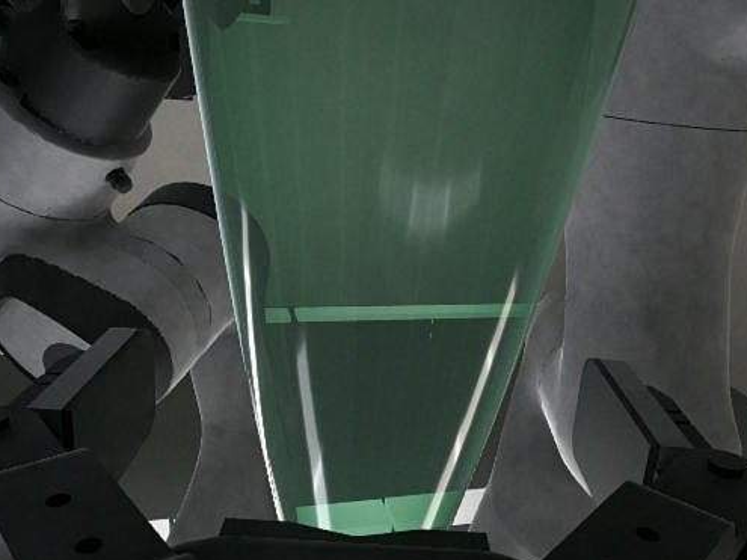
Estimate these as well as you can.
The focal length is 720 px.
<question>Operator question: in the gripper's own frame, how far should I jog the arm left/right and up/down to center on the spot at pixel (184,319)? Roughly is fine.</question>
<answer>In the gripper's own frame, pointing the fingers straight at the spot at pixel (184,319) calls for a shift of 4 in to the left and 3 in down.</answer>
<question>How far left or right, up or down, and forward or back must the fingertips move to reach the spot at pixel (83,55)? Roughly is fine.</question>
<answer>It needs 5 in to the left, 3 in up and 8 in forward.</answer>
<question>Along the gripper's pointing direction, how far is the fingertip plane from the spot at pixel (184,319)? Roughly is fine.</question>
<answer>About 10 in, forward only.</answer>
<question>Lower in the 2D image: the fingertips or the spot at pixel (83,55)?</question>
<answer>The fingertips are lower in the 2D image.</answer>
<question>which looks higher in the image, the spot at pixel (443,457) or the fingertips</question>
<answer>In the image, the fingertips appear higher than the spot at pixel (443,457).</answer>
